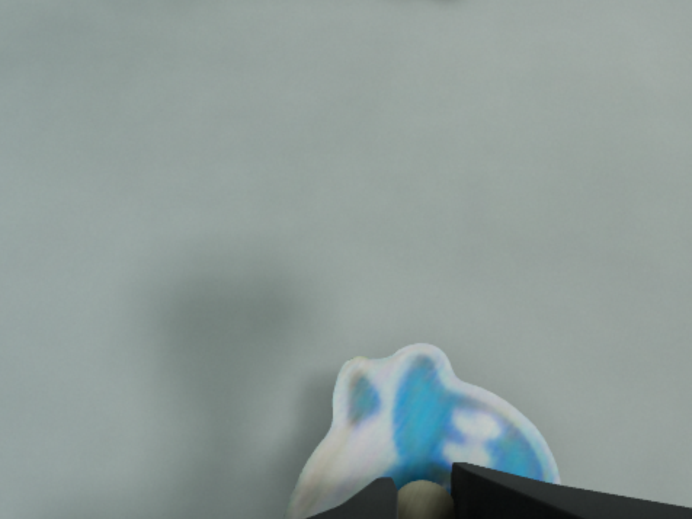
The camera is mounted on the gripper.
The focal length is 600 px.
Say whether the spot at pixel (451, 79) sits closer to the lens than the spot at pixel (416, 308) does.
1) Yes 2) No
2
Camera distance of the spot at pixel (339, 508)?
1) 13.4 cm 2) 7.2 cm
2
Estimate the distance from the camera to the spot at pixel (16, 182).
1) 21.1 cm 2) 32.3 cm
1
Which lies at the greater depth: the spot at pixel (55, 396) or the spot at pixel (228, 7)?
1) the spot at pixel (55, 396) 2) the spot at pixel (228, 7)
2
How far away does the spot at pixel (220, 397) sit from the point where this was shot?
1) 17.4 cm 2) 10.7 cm
1
Please compute the straight-line distance between the spot at pixel (451, 79) and the spot at pixel (55, 396).
1) 17.1 cm 2) 8.5 cm
1
